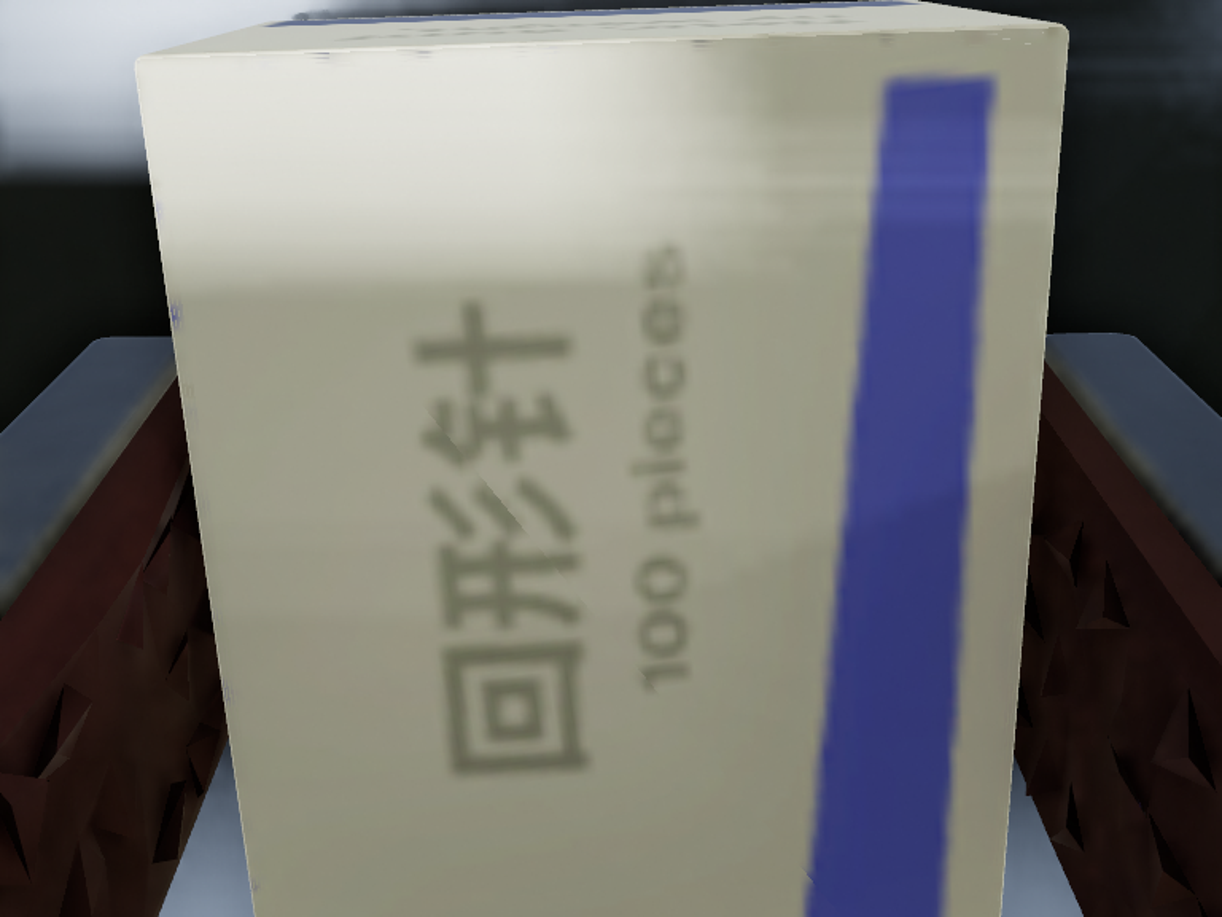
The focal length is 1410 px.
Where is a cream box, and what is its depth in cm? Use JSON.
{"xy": [586, 473], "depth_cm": 6.0}
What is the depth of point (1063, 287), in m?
0.087
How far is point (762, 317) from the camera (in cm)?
5.8
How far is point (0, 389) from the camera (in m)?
0.088
